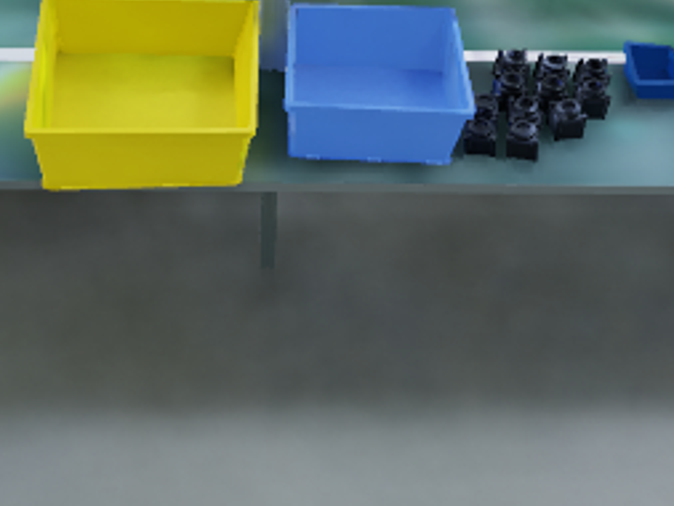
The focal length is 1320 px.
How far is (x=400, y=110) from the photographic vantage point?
9.065 feet

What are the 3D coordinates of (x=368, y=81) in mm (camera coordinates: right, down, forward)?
(75, -400, 3073)

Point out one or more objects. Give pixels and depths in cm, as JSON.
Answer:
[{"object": "blue plastic bin", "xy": [347, 91], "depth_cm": 304.3}, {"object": "yellow plastic bin", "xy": [105, 73], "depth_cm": 299.5}, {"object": "small blue bin", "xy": [643, 59], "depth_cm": 314.1}]

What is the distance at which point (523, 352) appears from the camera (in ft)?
11.48

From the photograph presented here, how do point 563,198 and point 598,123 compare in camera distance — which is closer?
point 598,123

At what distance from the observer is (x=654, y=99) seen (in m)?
3.09

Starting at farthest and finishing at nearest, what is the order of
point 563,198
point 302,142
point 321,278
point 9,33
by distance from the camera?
point 563,198
point 321,278
point 9,33
point 302,142

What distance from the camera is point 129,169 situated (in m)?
2.74

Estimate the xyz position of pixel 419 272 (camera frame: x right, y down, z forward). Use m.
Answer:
(0.230, 0.056, 3.677)

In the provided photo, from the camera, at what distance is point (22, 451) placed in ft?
10.55

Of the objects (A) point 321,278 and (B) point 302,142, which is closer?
(B) point 302,142

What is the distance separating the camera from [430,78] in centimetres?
309.3

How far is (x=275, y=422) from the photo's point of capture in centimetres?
330.8

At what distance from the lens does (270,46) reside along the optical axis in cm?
303.2

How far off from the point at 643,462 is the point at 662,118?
0.87 metres

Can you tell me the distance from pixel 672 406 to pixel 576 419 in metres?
0.26

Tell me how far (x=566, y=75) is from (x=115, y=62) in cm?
103.3

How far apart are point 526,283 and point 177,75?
1211 millimetres
